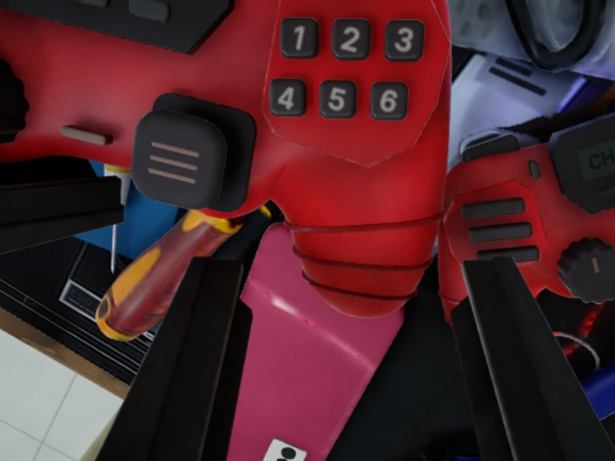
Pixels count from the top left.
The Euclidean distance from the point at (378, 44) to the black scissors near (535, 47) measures five inches.
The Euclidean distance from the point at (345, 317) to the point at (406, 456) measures four inches.
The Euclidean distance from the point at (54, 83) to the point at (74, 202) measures one inch.
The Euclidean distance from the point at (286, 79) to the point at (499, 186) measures four inches.
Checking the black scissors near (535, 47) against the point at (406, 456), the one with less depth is the black scissors near (535, 47).
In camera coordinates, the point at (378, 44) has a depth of three inches.
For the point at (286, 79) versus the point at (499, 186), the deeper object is the point at (499, 186).
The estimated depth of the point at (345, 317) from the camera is nine inches.
